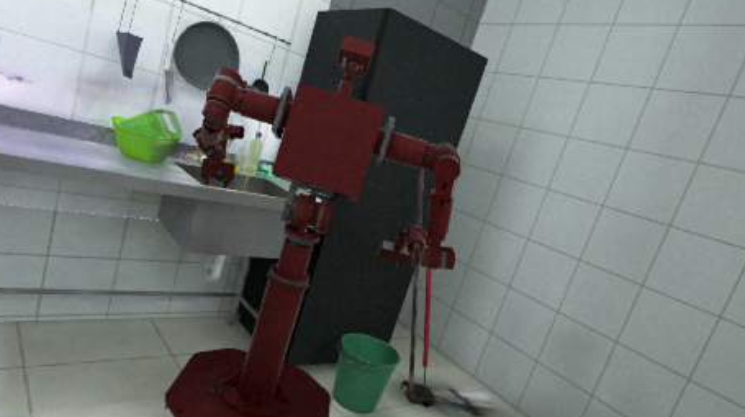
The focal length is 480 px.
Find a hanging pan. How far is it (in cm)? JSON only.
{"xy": [192, 49], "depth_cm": 216.9}
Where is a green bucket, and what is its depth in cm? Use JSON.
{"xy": [374, 358], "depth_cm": 238.3}
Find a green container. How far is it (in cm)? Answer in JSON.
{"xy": [162, 147], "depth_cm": 190.7}
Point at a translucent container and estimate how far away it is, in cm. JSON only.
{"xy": [146, 123], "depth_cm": 187.4}
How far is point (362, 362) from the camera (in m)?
2.124
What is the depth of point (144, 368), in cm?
207.3
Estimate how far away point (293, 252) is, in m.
1.551
